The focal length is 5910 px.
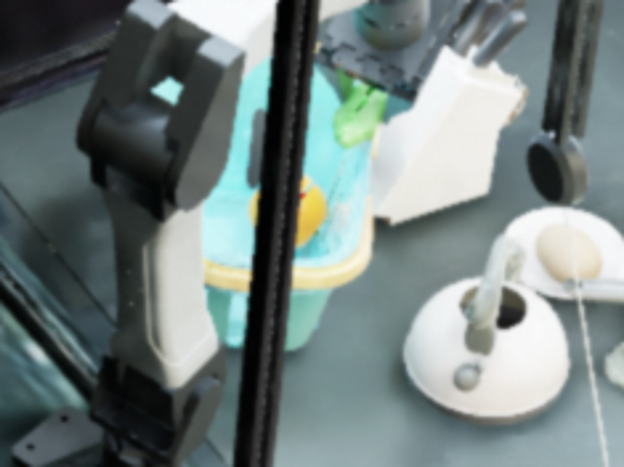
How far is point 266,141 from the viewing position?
3706mm

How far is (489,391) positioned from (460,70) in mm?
273

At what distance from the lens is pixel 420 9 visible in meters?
4.348

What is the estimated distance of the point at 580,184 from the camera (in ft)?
12.111

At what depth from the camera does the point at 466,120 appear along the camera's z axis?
461.2 centimetres

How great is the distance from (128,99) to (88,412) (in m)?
0.336

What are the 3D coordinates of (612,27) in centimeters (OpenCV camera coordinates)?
(24.6, -16.9, 485.0)

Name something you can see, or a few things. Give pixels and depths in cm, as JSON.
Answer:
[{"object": "toy kettle", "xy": [487, 340], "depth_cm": 445.9}]

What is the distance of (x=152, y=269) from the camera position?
420.1cm

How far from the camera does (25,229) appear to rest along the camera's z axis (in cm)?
462.4

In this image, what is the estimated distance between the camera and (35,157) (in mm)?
4684

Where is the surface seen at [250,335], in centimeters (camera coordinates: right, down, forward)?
(-3.9, 6.6, 381.9)

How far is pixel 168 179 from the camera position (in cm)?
410.2

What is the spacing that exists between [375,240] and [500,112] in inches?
5.53

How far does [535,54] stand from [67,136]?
399 millimetres
